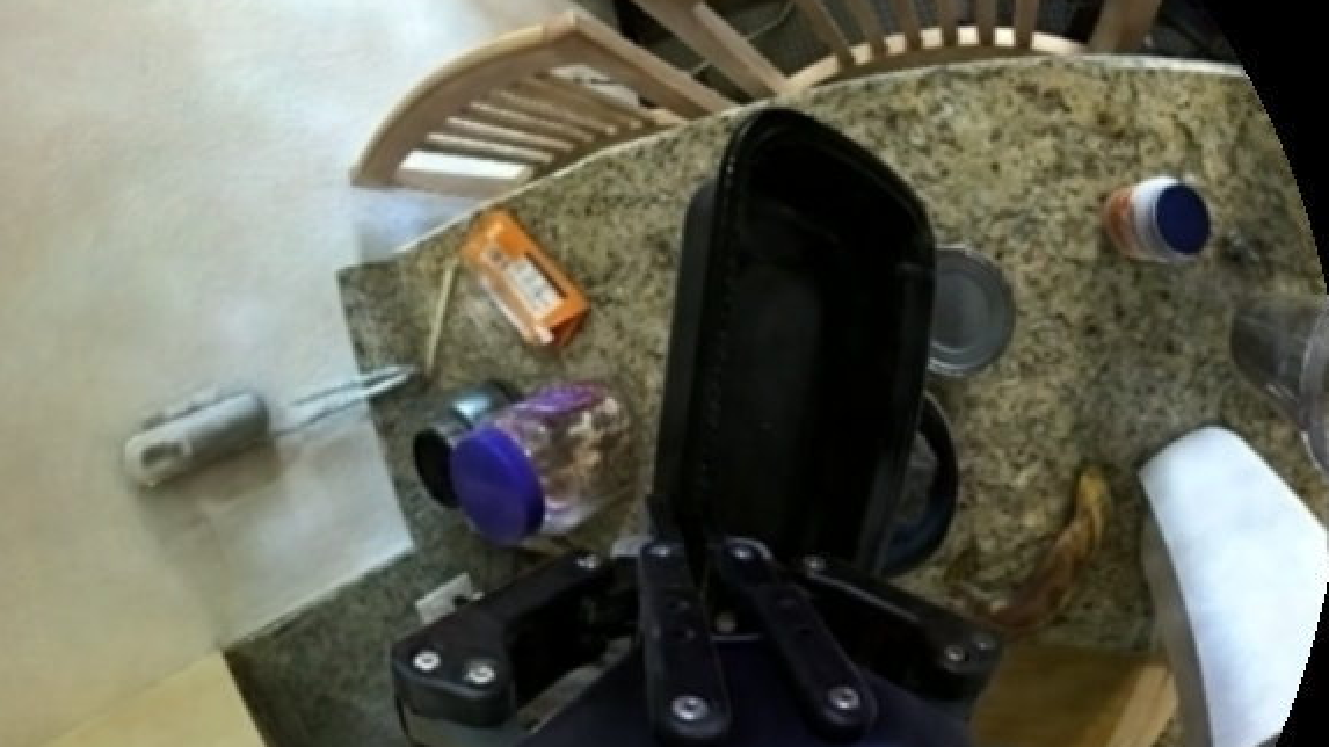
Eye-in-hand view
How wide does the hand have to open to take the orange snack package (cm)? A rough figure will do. about 8 cm
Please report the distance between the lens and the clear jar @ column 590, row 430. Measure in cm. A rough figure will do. about 50 cm
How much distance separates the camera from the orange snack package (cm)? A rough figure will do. about 56 cm
